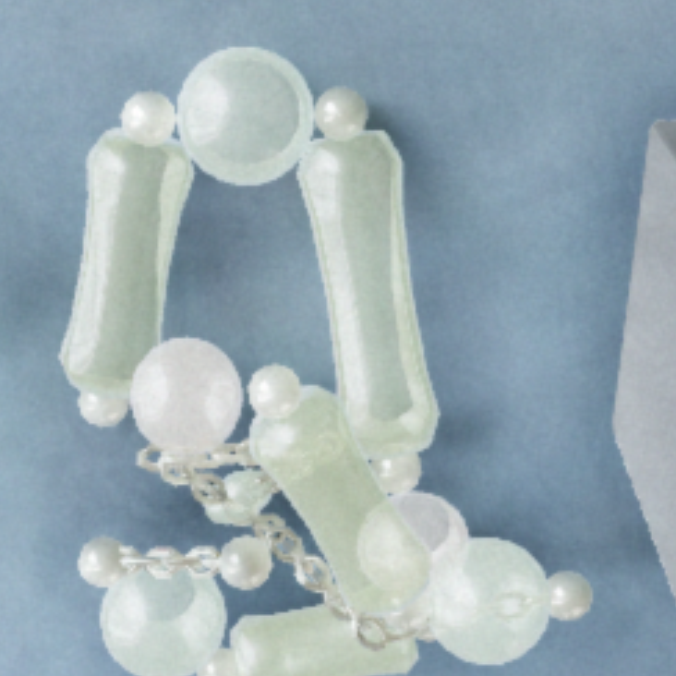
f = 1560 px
(1) Camera distance of point 167,461?
Solution: 9.2 cm
(2) Estimate the distance between the camera and the green jade bracelet at 488,610.
Solution: 9.4 cm
(3) What is the true 3D distance from the green jade bracelet at 488,610 to point 167,461?
Solution: 2.1 cm
(4) If I'm looking through this camera, how far away is point 657,270?
Solution: 8.1 cm
